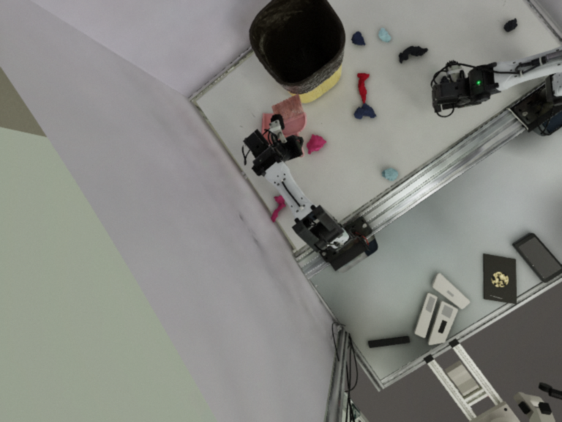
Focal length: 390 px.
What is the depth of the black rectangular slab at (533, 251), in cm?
120.0
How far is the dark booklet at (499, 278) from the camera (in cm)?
130.9
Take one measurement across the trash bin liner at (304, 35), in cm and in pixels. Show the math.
Physical span ≈ 25.1 cm
Edge pixels: (264, 66), (335, 12)
Apparent span = √((335 − 264)² + (66 − 12)²) = 89 px
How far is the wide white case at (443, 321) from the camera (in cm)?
135.1
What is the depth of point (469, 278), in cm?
130.8
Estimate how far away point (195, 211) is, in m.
0.84
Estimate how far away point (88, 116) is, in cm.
68.9
